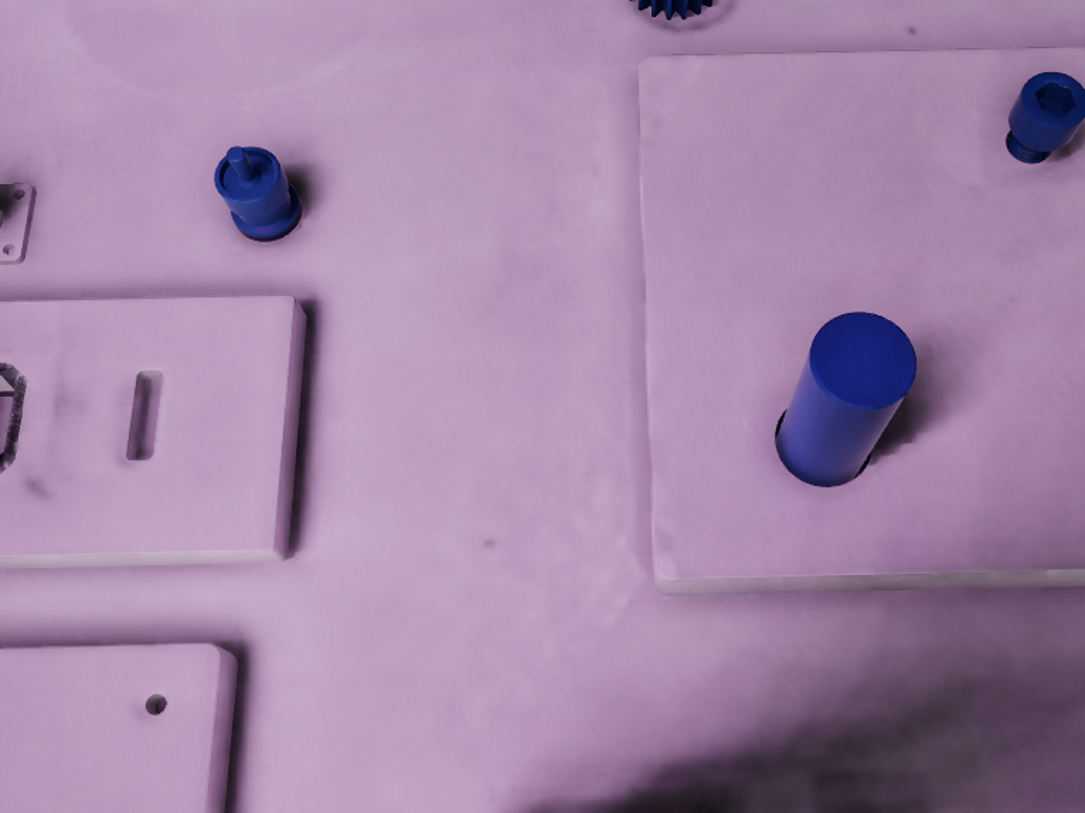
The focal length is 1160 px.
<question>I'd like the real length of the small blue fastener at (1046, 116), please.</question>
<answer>18 millimeters</answer>
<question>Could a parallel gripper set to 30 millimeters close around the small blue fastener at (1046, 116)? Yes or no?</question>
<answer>yes</answer>
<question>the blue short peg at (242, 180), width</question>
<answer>12 millimeters</answer>
